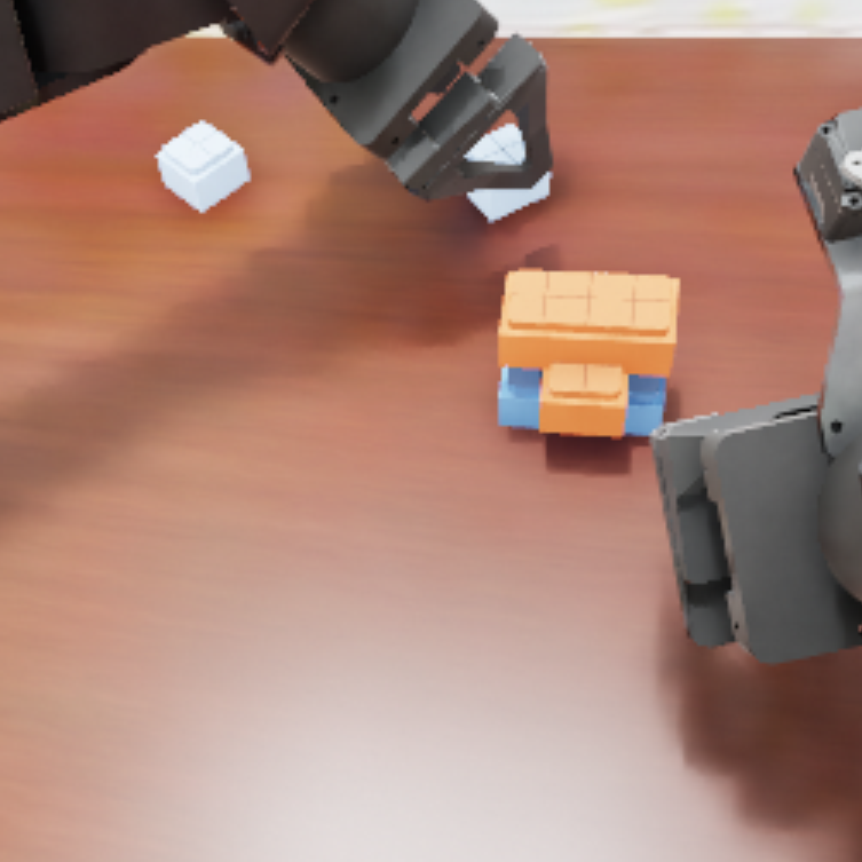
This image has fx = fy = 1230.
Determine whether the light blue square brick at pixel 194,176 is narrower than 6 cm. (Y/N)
Y

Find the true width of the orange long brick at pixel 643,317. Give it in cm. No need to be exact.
4 cm

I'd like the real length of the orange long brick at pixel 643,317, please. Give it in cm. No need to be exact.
6 cm

